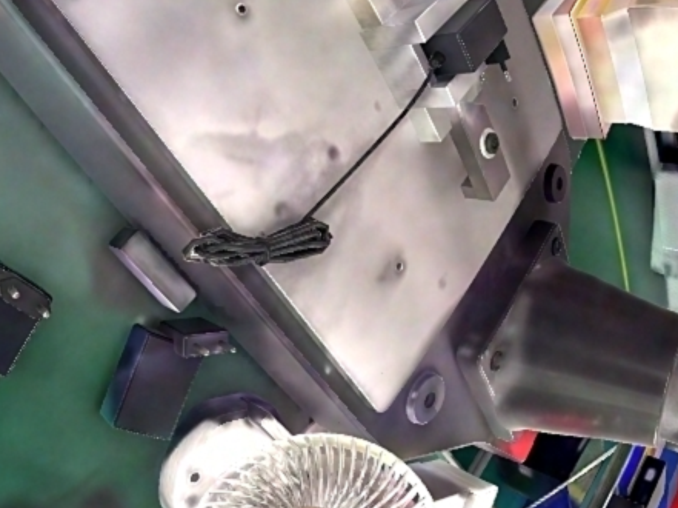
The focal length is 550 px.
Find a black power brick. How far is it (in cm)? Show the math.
Location: (159, 405)
Endpoints: (145, 435), (192, 317)
Size in pixels = sqrt((192 - 145)**2 + (435 - 317)**2) = 127 px
Actual size ~ 8.4 cm
Distance from the camera = focal length * actual size / size in pixels = 550 * 8.4 / 127 = 36.4 cm
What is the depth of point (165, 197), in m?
0.255
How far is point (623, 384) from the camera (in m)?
0.368
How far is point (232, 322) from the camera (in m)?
0.357
